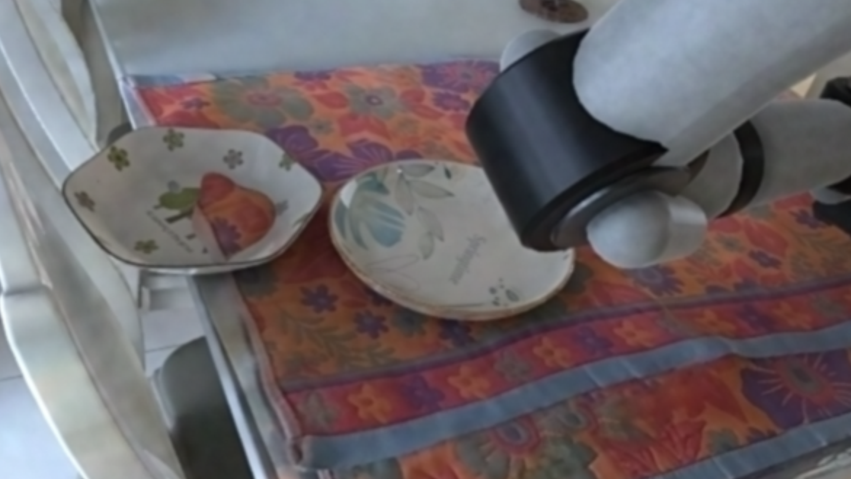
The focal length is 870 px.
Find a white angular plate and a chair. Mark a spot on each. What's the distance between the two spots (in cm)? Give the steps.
White angular plate: at (136, 216), depth ≈ 71.0 cm
Chair: at (170, 433), depth ≈ 91.7 cm
Gap across the image ≈ 23.2 cm
Depth gap = 91.7 - 71.0 = 20.7 cm
Distance = √(gap across the image² + depth gap²) = √(23.2² + 20.7²) = 31.1 cm
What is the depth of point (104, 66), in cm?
149.7
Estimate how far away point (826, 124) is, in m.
0.50
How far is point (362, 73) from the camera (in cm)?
98.0
